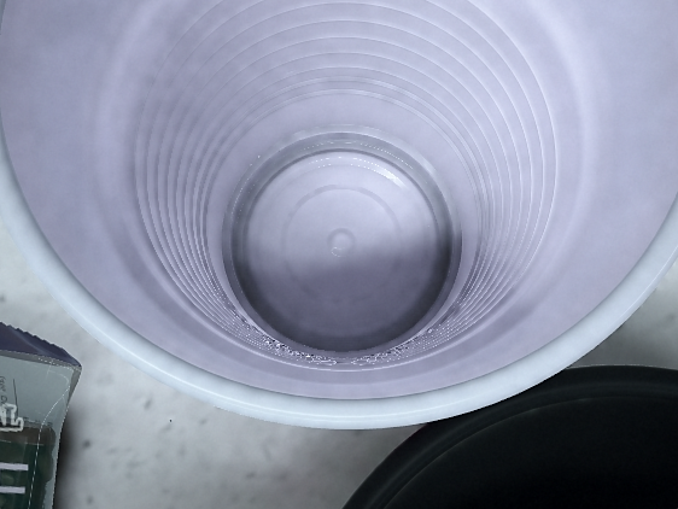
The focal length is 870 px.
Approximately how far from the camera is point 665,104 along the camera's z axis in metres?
0.11

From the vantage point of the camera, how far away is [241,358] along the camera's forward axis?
12.8 centimetres

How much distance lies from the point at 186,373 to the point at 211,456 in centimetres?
12.1

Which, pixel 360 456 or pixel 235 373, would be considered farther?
pixel 360 456

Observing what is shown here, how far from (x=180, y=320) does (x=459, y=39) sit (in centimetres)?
7.8

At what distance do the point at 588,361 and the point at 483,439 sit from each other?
0.202 feet

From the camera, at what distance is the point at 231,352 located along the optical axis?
12.8 cm

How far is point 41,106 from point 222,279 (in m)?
0.09

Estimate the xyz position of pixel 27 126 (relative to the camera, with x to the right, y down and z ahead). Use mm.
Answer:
(-40, -16, 110)

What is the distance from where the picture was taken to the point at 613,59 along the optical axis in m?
0.13

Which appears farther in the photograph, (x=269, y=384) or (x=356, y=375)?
(x=356, y=375)

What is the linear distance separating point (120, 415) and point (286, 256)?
0.06 m

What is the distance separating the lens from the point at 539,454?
17.9 centimetres

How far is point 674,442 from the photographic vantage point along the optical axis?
172mm

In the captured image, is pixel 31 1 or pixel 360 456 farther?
pixel 360 456

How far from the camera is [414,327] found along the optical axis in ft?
0.69

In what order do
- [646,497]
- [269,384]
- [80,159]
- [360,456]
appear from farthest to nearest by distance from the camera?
1. [360,456]
2. [646,497]
3. [80,159]
4. [269,384]

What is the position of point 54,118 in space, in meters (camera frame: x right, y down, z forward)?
(-0.040, -0.019, 0.120)

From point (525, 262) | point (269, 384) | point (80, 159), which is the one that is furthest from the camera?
point (525, 262)

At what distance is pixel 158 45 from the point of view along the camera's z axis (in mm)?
148

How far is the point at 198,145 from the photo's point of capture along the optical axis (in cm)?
18.1

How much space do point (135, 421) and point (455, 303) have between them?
8.3cm

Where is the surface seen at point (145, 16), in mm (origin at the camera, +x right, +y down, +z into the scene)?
(-31, -39, 140)
